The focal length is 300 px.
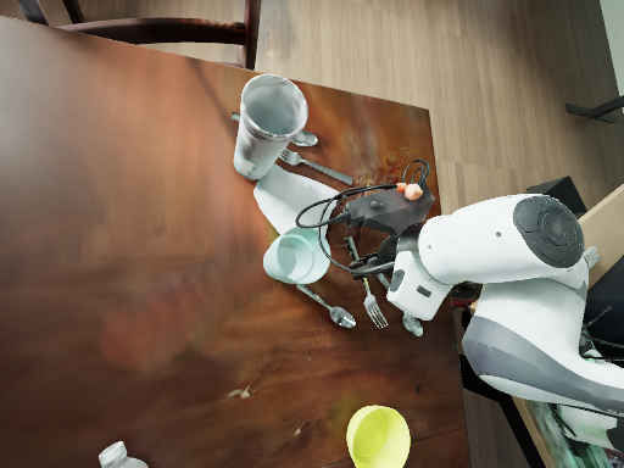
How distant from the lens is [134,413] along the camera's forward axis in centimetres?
46.0

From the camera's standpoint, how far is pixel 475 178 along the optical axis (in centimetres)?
188.2

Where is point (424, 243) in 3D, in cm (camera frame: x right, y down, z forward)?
(13.6, 1.1, 36.6)

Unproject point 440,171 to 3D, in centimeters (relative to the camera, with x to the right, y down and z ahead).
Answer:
(76.0, -37.1, 179.5)

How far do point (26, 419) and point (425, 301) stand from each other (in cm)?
56.3

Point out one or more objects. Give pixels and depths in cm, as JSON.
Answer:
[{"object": "utensil", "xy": [295, 159], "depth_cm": 62.1}, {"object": "silver fork", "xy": [371, 300], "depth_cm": 59.5}, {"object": "yellow container", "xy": [369, 427], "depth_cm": 58.2}, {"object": "tall cup", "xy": [269, 98], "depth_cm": 45.2}]

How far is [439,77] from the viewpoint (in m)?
1.91

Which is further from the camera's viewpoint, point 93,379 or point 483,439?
point 483,439

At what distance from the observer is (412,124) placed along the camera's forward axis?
29.69 inches

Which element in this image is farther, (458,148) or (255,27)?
(458,148)

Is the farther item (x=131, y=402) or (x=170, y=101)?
(x=170, y=101)

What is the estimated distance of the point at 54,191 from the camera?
47.1 centimetres

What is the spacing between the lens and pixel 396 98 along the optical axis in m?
1.76

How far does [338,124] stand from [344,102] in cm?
6.0

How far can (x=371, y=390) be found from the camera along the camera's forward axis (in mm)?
599

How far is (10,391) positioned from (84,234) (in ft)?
0.76

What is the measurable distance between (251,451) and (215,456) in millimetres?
59

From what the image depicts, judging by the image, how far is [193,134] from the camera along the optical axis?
0.56 metres
